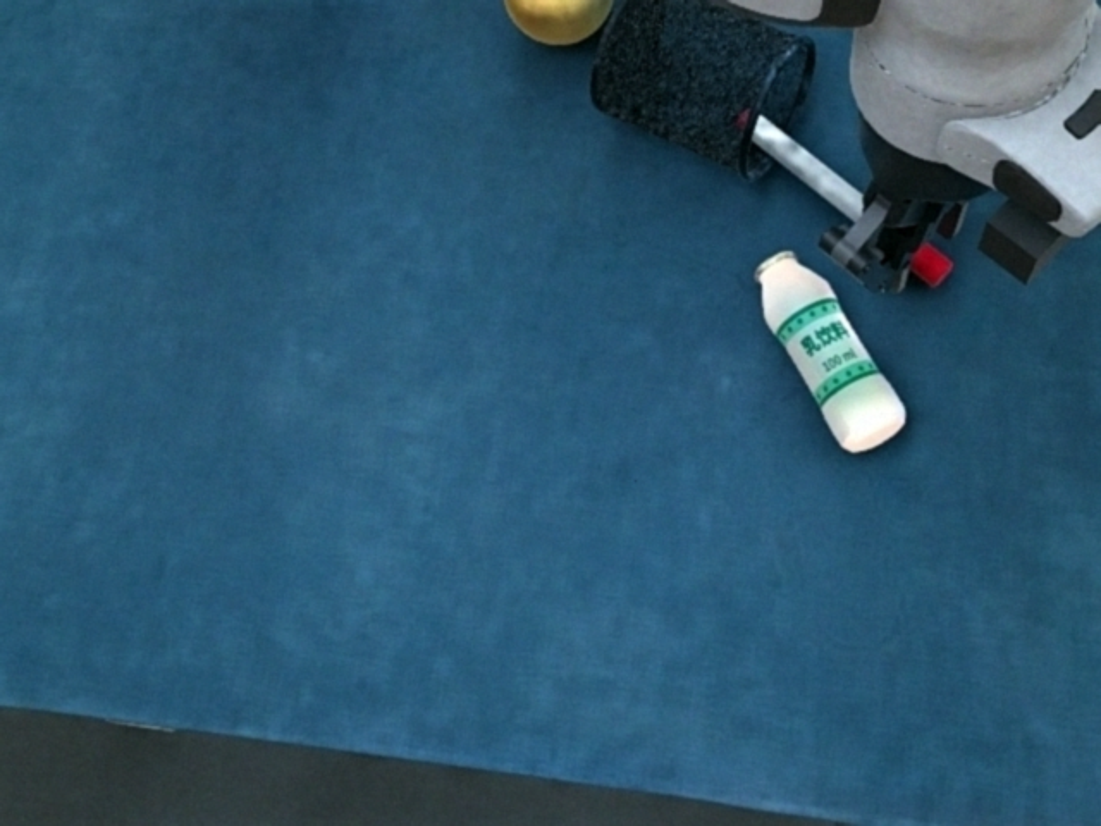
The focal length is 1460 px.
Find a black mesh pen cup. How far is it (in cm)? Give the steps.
Position in the image: (621, 52)
Opposite edges: (600, 41), (797, 115)
Span in pixels = √((797 - 600)² + (115 - 41)²) = 210 px
Real span ≈ 12.3 cm
Depth = focal length · real span / span in pixels = 1460 · 12.3 / 210 = 85.5 cm
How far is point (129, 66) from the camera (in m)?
0.91
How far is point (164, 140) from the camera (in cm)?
89.2
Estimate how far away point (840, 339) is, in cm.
75.1
